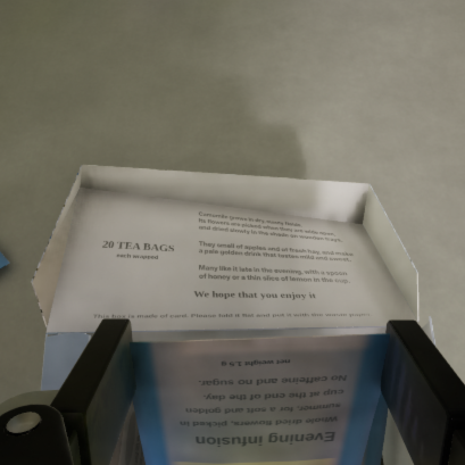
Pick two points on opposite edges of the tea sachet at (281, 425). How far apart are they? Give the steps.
Real size ≈ 6.6 cm
Edge pixels: (138, 430), (371, 423)
Size in the image = √((371 - 138)² + (430 - 423)²) = 233 px
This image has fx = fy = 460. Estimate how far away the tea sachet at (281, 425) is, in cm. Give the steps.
Depth = focal length · real size / size in the image = 460 · 6.6 / 233 = 13.0 cm
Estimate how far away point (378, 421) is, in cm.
18.9
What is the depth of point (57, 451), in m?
0.068
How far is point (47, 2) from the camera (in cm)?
37.3
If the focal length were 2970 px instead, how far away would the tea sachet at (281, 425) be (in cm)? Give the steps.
Depth = focal length · real size / size in the image = 2970 · 6.6 / 233 = 84.1 cm
